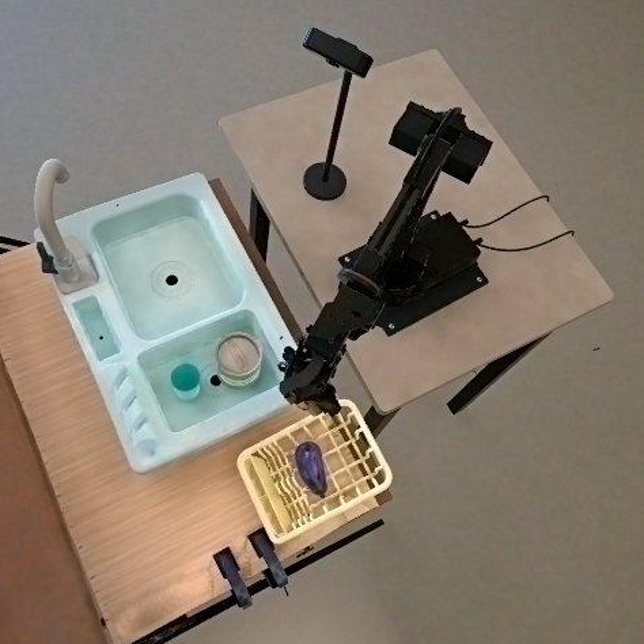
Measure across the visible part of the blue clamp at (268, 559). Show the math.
Physical span ≈ 8.1 cm
Endpoints: (255, 531), (281, 587)
Span in the image = √((281 - 255)² + (587 - 531)²) = 62 px
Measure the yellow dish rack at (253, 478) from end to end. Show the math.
Physical span ≈ 18.1 cm
Endpoints: (252, 502), (374, 438)
Span in the image = √((374 - 252)² + (502 - 438)²) = 138 px
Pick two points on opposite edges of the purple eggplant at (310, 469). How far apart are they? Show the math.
Physical span ≈ 7.2 cm
Endpoints: (305, 441), (315, 494)
Span in the image = √((315 - 305)² + (494 - 441)²) = 54 px
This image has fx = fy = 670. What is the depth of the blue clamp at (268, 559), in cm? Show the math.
Distance from the camera = focal length × physical span / span in the image = 670 × 8.1 / 62 = 87.5 cm
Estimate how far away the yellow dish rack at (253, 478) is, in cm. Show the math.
Distance from the camera = focal length × physical span / span in the image = 670 × 18.1 / 138 = 87.9 cm
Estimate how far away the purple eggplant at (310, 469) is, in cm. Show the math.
Distance from the camera = focal length × physical span / span in the image = 670 × 7.2 / 54 = 89.3 cm
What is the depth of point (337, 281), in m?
1.10
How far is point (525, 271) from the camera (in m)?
1.15
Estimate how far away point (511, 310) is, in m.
1.12
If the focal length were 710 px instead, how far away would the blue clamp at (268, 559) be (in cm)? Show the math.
Distance from the camera = focal length × physical span / span in the image = 710 × 8.1 / 62 = 92.8 cm
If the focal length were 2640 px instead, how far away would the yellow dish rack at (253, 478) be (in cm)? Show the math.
Distance from the camera = focal length × physical span / span in the image = 2640 × 18.1 / 138 = 346.3 cm
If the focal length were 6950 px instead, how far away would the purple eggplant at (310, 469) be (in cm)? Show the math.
Distance from the camera = focal length × physical span / span in the image = 6950 × 7.2 / 54 = 926.7 cm
